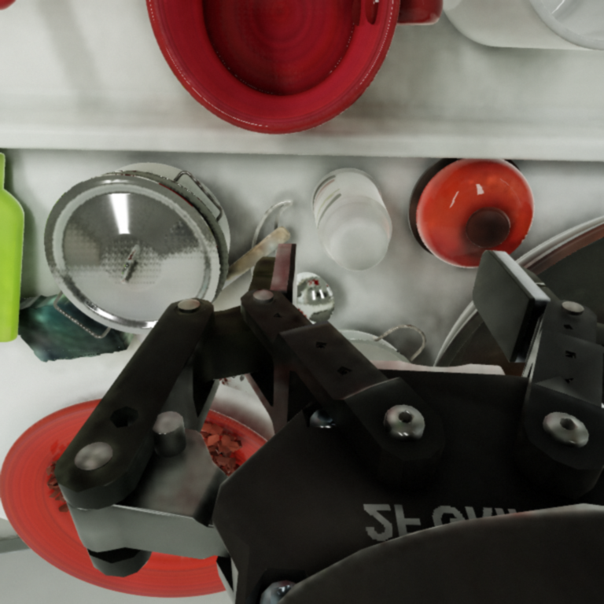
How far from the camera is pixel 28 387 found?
35.6cm

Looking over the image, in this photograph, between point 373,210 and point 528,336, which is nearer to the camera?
point 528,336

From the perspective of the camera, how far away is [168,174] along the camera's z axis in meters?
0.256

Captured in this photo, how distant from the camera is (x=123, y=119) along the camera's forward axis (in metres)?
0.240

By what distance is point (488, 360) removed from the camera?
1.125ft

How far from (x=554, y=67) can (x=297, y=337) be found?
0.791 feet

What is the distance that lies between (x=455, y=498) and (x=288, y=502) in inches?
1.03

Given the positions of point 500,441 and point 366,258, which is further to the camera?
point 366,258

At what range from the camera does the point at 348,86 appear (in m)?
0.181

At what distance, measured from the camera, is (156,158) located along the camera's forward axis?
0.889 ft

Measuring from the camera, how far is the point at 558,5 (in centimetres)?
22.5

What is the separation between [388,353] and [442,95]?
0.168 m

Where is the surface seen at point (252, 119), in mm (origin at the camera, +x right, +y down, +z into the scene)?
(-20, -73, 181)

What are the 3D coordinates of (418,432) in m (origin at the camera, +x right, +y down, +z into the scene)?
(0.018, 0.020, 0.071)

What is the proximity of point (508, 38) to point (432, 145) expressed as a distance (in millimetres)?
58

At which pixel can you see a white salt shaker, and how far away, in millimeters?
(366,222), 219 millimeters

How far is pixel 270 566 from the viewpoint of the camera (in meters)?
0.061

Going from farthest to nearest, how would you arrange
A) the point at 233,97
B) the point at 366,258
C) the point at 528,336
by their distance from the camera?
the point at 366,258, the point at 233,97, the point at 528,336
